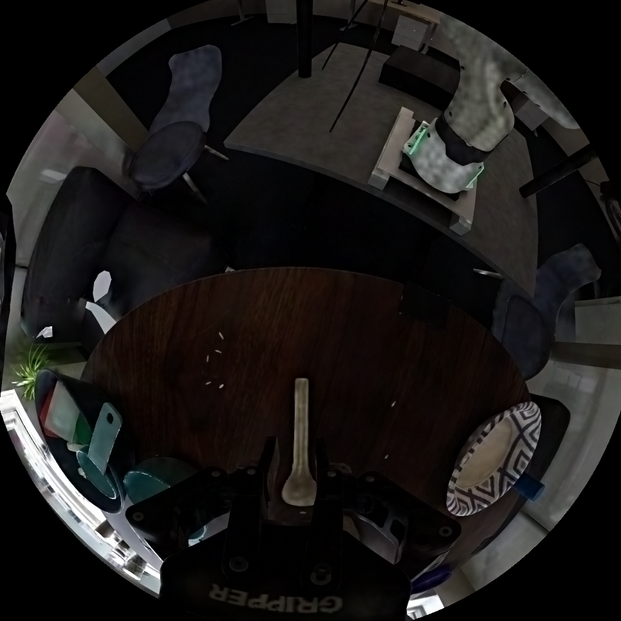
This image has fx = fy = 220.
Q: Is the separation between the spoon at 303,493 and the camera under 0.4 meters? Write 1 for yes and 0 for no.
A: 1
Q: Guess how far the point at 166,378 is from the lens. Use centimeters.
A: 17.3 centimeters
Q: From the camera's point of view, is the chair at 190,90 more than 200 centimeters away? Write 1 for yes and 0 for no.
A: 0
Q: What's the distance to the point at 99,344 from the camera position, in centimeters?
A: 17.3 centimeters
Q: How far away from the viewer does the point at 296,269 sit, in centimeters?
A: 17.8 centimeters
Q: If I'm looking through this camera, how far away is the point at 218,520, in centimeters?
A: 16.6 centimeters
